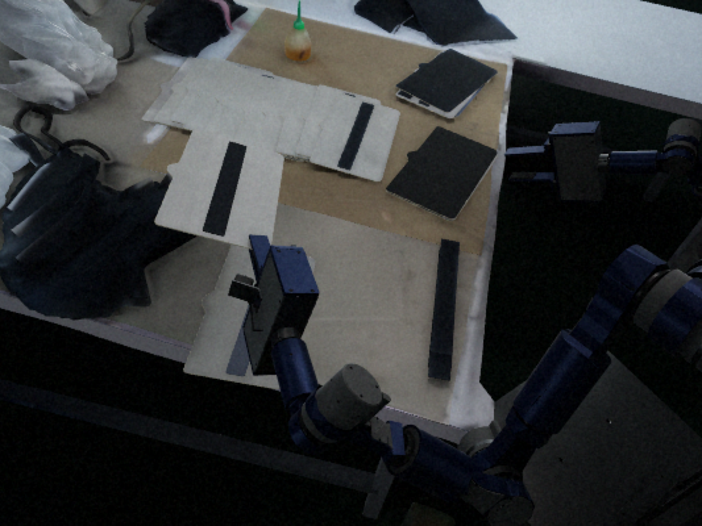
Estimate depth: the dark grey panel at pixel (449,80). Spell it out.
One hundred fifty-four centimetres.
How far away from the viewer does the white panel at pixel (360,136) sit? Spell it out.
One hundred thirty-five centimetres.
Looking at this photo, what's the depth of the black strip at pixel (447,279)? Spell it out.
One hundred nine centimetres.
Report the point-to-point distance between the point at (135,303) and the black strip at pixel (447,279). Spell it out.
Fifty-five centimetres.
How far does the camera sit from the point at (436,249)? Spell it out.
One hundred sixteen centimetres.
